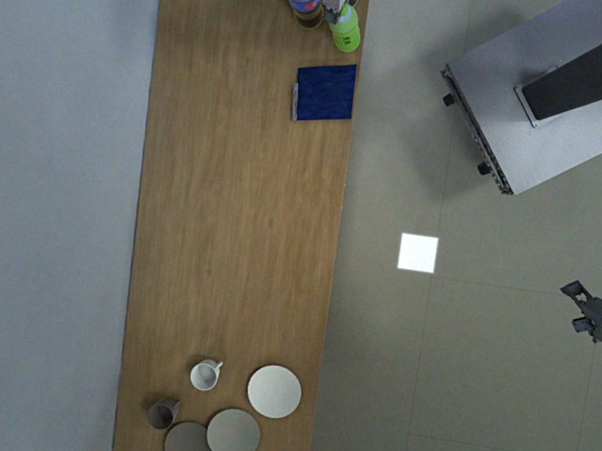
- What depth does the camera see the white cup near (199, 373) at? Use m.
- The camera is 1.34 metres from the white cup near (199, 373).
- For this image, is the camera closer to the green drink bottle near (345, 34) or not, when compared with the grey plate near (238, 425)?
- Yes
- Camera-to-grey cup near (163, 417) range? Use m.
- Approximately 1.36 metres.
- distance from camera to the white plate near (276, 390)? Use m.
- Depth: 1.33 metres.
- closest to cam between the point at (541, 134) and the point at (269, 38)?
- The point at (269, 38).
- What's the range from the camera to the blue folded cloth near (311, 95)? Use m.
- About 1.23 metres from the camera.
- Depth to the point at (181, 263), please. Use m.
- 1.32 metres.
